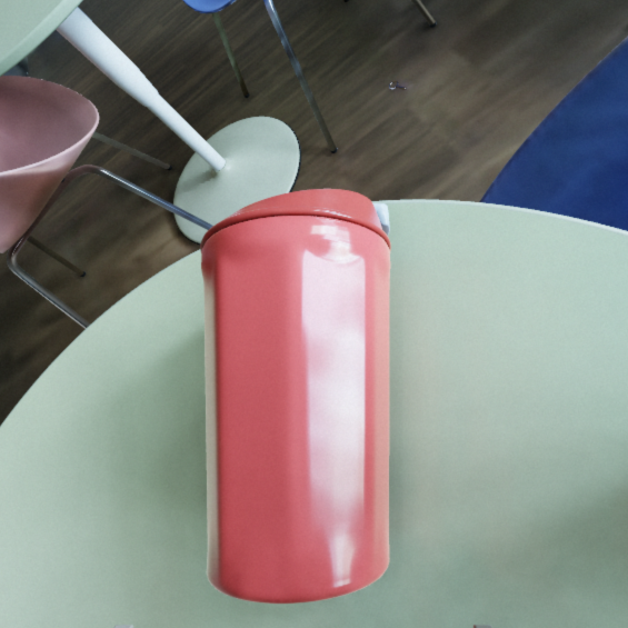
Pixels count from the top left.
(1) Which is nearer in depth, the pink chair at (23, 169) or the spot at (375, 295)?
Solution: The spot at (375, 295).
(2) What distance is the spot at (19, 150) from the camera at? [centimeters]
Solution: 108.9 cm.
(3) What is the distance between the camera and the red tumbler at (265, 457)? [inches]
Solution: 5.4 in.
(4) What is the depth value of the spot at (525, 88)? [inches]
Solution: 37.0 in.
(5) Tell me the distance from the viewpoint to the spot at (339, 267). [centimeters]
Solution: 15.0 cm.
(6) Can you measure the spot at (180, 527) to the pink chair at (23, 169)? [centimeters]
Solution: 79.7 cm.
